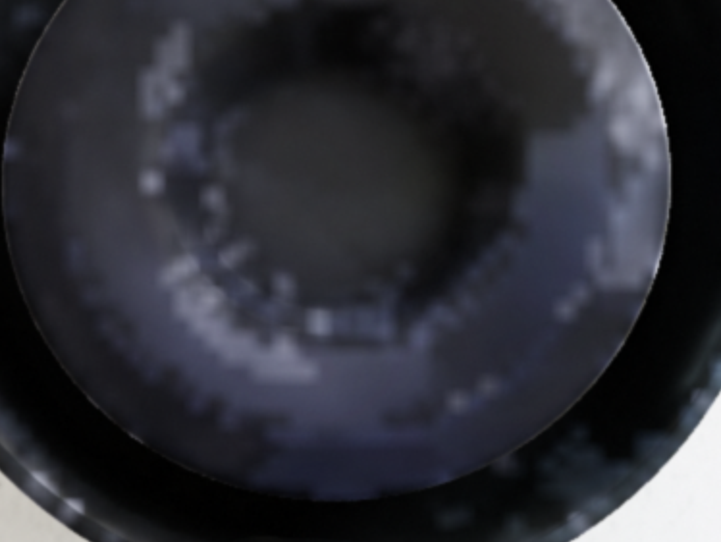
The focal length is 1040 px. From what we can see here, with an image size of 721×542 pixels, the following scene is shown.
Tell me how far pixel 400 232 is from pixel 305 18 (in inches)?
1.46

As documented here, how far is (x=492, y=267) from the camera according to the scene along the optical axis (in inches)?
6.11

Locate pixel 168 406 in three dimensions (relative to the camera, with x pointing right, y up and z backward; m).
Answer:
(-0.027, -0.019, -0.146)

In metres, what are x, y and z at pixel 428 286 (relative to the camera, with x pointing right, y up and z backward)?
(0.010, -0.002, -0.161)

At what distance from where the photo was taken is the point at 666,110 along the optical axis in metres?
0.183

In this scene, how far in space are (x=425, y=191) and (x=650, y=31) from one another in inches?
1.97

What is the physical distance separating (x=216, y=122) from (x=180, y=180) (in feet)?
0.041

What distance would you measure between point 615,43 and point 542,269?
0.120ft

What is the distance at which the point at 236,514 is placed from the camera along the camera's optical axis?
0.168m

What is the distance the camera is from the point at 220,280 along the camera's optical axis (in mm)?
157

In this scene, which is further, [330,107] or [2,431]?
[330,107]

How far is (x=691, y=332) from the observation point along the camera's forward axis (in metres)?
0.164

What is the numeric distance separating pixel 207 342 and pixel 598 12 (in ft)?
0.253

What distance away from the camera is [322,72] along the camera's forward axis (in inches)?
6.67

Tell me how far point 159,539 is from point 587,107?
88 mm

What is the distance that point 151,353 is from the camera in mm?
147

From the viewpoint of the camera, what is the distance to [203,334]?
149 millimetres

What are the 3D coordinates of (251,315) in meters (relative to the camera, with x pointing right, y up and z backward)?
(-0.016, -0.006, -0.153)

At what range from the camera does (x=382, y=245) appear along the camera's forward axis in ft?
0.549

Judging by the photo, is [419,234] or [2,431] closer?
[2,431]
